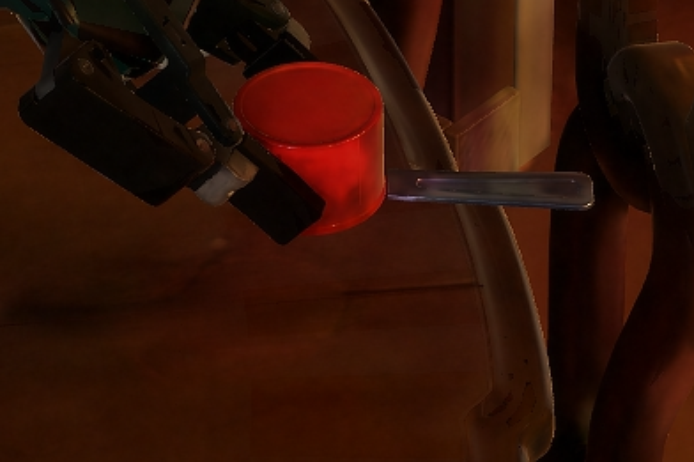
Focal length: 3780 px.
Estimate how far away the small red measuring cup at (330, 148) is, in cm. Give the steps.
True size ≈ 5.9 cm
Edge pixels: (283, 63), (369, 217)
Apparent size = √((369 − 283)² + (217 − 63)²) = 176 px
Depth = focal length × true size / apparent size = 3780 × 5.9 / 176 = 126.7 cm
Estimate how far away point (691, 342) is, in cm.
150.9
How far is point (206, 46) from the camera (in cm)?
127.1
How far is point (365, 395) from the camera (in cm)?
125.3
